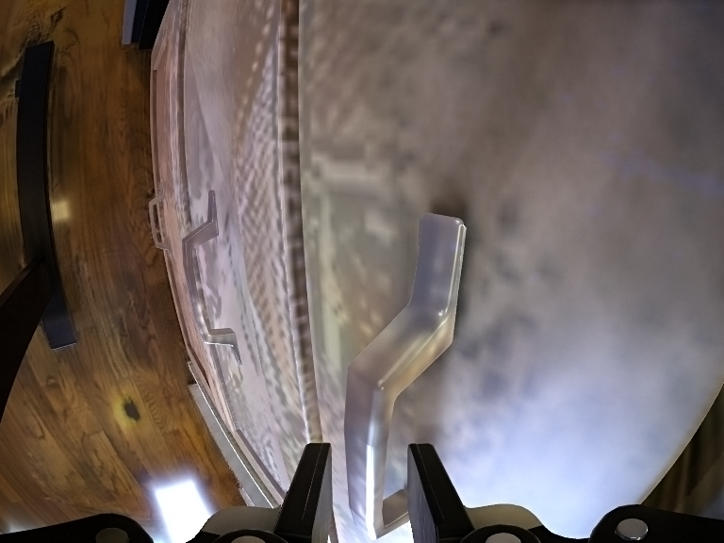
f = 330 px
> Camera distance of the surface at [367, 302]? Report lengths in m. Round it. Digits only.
0.10
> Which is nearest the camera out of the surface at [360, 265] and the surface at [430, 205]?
surface at [430, 205]
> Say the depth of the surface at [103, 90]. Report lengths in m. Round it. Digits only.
0.50
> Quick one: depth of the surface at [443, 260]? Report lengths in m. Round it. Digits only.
0.07
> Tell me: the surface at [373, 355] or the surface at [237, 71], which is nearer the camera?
surface at [373, 355]
